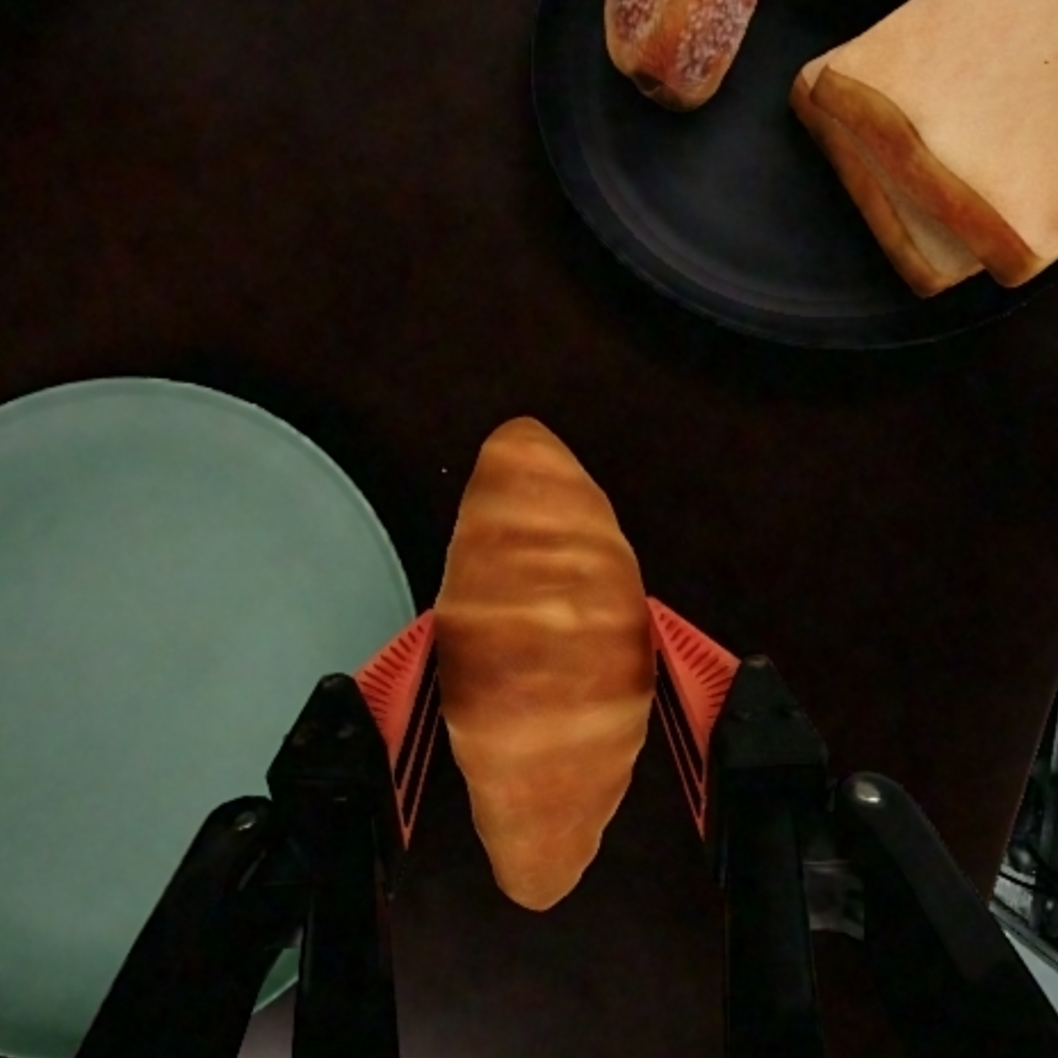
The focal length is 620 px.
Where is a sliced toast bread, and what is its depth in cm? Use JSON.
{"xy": [951, 60], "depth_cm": 23.0}
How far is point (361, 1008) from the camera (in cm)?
8.5
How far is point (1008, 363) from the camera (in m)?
0.27
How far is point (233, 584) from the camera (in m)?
0.26
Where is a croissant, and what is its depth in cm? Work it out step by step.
Location: (541, 758)
Edge pixels: (515, 417), (571, 888)
Size in pixels = sqrt((571 - 515)**2 + (888 - 417)**2) = 474 px
Actual size ~ 14.1 cm
Distance from the camera = focal length * actual size / size in pixels = 620 * 14.1 / 474 = 18.4 cm
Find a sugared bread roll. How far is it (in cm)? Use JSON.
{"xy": [680, 35], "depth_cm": 23.9}
